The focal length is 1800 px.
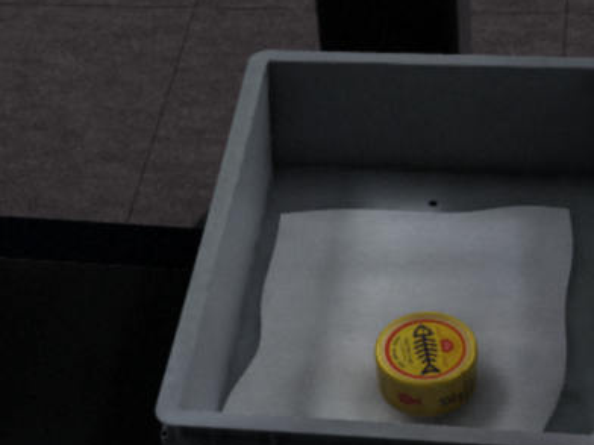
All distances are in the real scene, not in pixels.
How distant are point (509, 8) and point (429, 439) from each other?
70.92 inches

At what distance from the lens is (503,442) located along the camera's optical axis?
112.9 cm

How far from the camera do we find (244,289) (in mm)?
1397

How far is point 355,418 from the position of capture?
4.234 ft

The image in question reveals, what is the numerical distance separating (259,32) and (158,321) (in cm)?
152.4

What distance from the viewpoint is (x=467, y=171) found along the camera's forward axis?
4.846 ft

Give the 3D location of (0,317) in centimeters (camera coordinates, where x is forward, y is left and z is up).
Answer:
(140.7, 23.1, -7.4)

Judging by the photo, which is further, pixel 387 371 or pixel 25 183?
pixel 25 183

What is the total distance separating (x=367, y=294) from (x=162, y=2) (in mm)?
1644

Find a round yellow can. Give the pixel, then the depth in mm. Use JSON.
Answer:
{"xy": [418, 382], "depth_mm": 1264}

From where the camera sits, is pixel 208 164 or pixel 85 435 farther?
pixel 208 164

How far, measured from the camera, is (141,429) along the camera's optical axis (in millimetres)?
1308

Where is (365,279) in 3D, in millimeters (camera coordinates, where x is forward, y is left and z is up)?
(1393, -53, -44)

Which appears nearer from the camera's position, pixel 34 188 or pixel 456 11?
pixel 456 11

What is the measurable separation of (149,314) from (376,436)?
31.1cm

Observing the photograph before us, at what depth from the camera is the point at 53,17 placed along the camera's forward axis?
2.943 meters

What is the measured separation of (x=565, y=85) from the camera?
1.406 metres

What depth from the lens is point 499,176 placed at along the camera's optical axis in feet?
4.827
